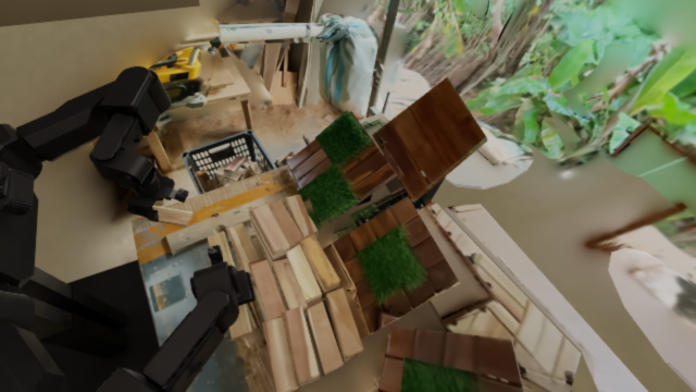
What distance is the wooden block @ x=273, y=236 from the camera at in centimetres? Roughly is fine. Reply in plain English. I'd say 80 cm.
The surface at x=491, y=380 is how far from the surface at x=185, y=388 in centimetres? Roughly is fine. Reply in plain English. I get 55 cm.
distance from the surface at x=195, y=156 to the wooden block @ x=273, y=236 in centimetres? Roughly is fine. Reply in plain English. About 87 cm.
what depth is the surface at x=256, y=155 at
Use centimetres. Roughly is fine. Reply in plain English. That's 157 cm.
